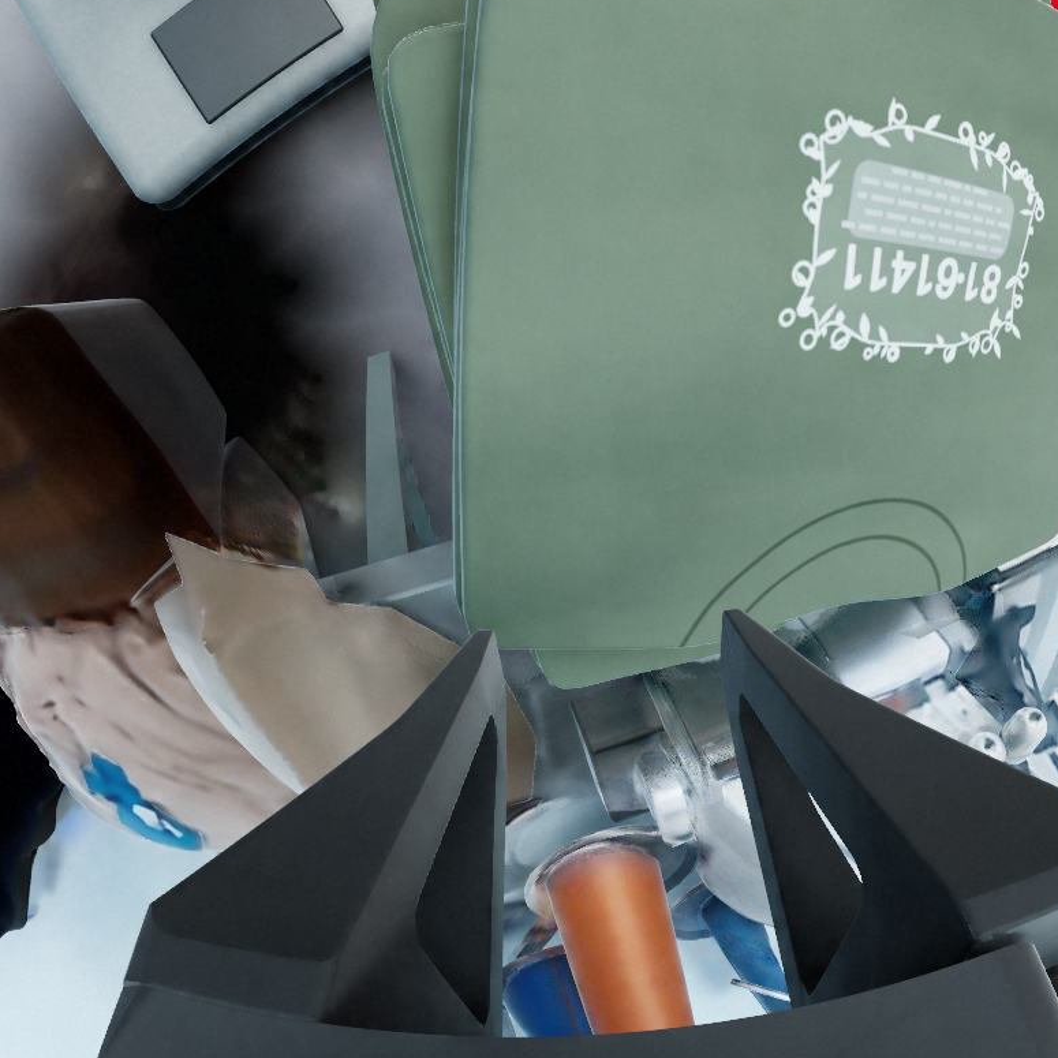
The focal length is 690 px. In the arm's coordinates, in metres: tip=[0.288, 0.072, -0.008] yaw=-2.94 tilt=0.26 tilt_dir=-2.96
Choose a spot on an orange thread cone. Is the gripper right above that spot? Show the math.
Orange thread cone: at (599, 948)
Where the gripper would land: (517, 455)
Gap right in the picture ≈ -0.001 m
Gap up in the picture ≈ -0.326 m
Picture right, in the arm's axes = (cos(yaw), sin(yaw)) = (cos(-2.94), sin(-2.94)) = (-0.980, -0.200)
Picture up, in the arm's axes = (-sin(yaw), cos(yaw)) = (0.200, -0.980)
Move = gap right · picture right + gap up · picture up = -0.001 · (-0.980, -0.200) + (-0.326) · (0.200, -0.980) = (-0.064, 0.320) m
New position = tip + move = (0.288, 0.072) + (-0.064, 0.320) = (0.224, 0.392) m
Length of the move = √((-0.064)² + 0.320²) = 0.326 m
Lined up (within 0.02 m)? 0.326 ≥ 0.02, so no
